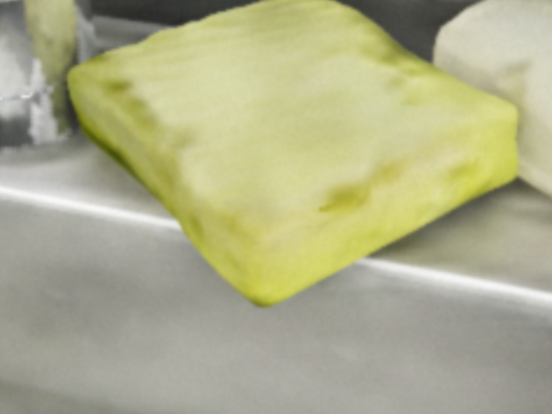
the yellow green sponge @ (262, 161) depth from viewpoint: 15.6 cm
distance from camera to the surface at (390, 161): 15.6 cm
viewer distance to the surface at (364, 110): 17.0 cm
